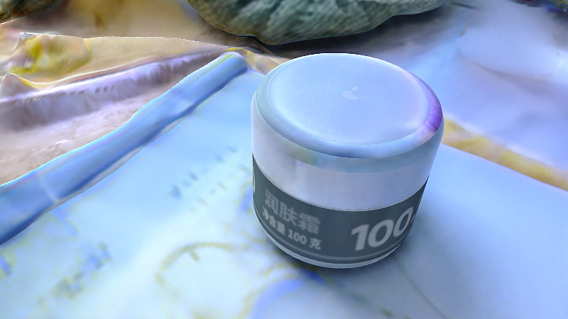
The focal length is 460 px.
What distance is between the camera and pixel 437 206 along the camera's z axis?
0.19 meters

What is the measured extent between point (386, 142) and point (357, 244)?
39 millimetres

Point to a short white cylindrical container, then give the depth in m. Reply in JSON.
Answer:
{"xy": [276, 216], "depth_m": 0.155}

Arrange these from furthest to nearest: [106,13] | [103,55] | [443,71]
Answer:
[106,13]
[443,71]
[103,55]

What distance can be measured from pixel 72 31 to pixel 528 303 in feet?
0.97

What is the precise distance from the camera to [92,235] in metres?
0.17

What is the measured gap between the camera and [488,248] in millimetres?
171

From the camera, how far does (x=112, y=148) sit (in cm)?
19.5

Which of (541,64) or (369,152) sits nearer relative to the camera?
(369,152)

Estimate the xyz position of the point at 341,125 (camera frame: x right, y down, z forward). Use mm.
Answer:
(17, -10, 135)

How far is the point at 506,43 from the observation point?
0.32 meters

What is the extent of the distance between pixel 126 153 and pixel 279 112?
0.09 meters

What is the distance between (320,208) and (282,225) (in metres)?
0.02

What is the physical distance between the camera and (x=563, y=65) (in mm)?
298

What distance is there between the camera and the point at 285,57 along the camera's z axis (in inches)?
11.51

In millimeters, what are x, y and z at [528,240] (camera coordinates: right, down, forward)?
(94, 31, 175)

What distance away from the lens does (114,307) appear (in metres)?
0.15

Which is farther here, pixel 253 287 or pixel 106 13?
pixel 106 13
